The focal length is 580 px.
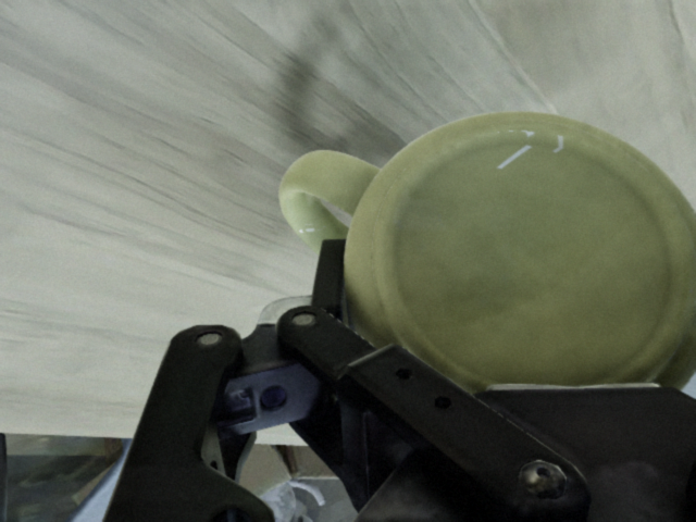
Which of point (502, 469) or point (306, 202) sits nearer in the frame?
point (502, 469)

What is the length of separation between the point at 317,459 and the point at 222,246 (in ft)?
4.10

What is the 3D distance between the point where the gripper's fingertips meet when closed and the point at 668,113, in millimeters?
154

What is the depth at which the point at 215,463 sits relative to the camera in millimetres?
97

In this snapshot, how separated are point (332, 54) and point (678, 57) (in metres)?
0.15

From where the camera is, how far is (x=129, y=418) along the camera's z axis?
0.35 m

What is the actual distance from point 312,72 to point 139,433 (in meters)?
0.13

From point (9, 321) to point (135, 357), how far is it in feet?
0.22

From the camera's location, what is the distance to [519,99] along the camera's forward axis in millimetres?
227

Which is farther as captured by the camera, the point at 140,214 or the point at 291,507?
the point at 291,507

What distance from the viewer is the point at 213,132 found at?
0.637 ft

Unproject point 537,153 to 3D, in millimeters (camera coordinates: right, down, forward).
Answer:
(46, -26, 140)

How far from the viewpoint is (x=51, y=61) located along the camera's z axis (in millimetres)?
157

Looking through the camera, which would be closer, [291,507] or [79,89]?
[79,89]

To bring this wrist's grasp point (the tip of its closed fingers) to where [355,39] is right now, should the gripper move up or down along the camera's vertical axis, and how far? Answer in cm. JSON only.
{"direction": "up", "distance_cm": 6.5}

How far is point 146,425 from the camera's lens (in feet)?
0.30

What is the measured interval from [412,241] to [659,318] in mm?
55

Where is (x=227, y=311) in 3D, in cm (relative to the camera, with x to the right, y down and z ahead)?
(-6.0, 2.5, 28.9)

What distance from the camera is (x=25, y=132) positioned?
173 mm

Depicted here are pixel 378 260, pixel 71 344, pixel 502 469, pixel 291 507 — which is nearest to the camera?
pixel 502 469

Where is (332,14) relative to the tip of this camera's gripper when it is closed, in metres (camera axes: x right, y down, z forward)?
(-0.047, -0.069, 0.001)

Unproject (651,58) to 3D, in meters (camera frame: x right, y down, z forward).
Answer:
(0.121, -0.081, 0.231)

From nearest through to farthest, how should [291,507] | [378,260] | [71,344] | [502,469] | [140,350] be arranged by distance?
[502,469], [378,260], [71,344], [140,350], [291,507]

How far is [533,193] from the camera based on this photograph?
0.14 meters

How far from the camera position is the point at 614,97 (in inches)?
9.61

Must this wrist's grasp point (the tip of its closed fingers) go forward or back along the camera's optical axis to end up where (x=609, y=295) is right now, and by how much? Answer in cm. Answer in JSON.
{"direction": "back", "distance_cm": 4.5}

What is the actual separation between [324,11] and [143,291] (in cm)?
14.7
